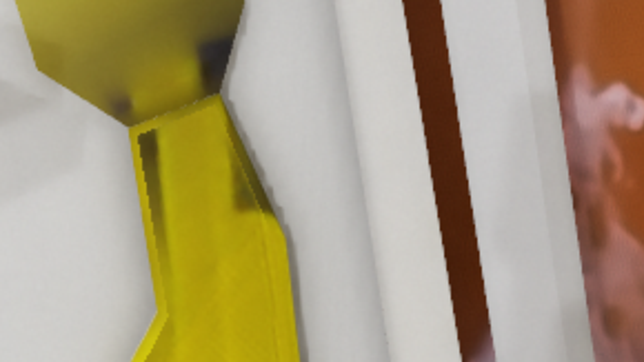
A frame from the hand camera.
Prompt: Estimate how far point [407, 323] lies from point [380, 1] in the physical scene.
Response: Around 7.6 cm, point to point.

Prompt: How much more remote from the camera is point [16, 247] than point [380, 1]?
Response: I'd say 5.6 cm.

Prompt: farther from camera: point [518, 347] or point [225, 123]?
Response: That would be point [225, 123].

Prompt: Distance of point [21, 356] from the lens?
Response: It's 26.6 cm away.

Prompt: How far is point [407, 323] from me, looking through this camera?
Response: The depth is 24.4 cm.

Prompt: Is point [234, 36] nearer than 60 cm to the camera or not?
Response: yes

